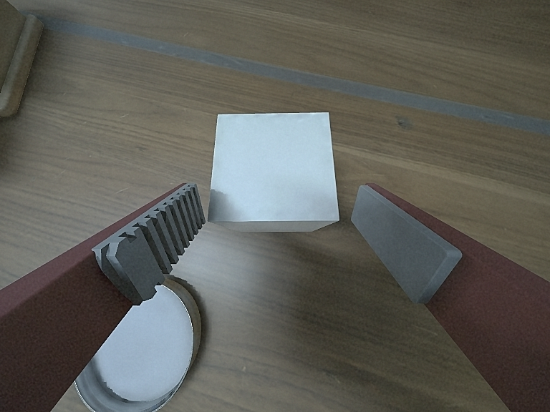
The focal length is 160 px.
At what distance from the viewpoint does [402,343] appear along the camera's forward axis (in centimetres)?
12.2

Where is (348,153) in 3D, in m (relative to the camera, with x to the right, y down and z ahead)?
(0.074, -0.053, 0.161)

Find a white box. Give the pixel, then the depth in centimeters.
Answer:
(258, 188), 8.4 centimeters

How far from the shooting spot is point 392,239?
0.049m

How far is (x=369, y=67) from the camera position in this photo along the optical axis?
0.612 ft

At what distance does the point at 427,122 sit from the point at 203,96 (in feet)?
0.803

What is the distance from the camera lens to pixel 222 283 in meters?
0.134

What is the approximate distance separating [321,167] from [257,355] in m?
0.145

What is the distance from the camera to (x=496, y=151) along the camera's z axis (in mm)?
159

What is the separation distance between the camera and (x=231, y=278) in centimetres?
13.5

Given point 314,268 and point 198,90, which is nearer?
point 314,268

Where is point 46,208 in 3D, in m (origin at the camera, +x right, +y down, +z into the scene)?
(-0.218, 0.002, 0.152)

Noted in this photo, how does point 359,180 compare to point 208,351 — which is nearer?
point 208,351

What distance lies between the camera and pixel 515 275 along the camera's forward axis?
0.027m

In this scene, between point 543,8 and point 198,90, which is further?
point 543,8

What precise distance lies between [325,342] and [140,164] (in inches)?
9.14

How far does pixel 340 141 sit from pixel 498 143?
15.7 centimetres

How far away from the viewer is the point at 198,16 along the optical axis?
0.212 m
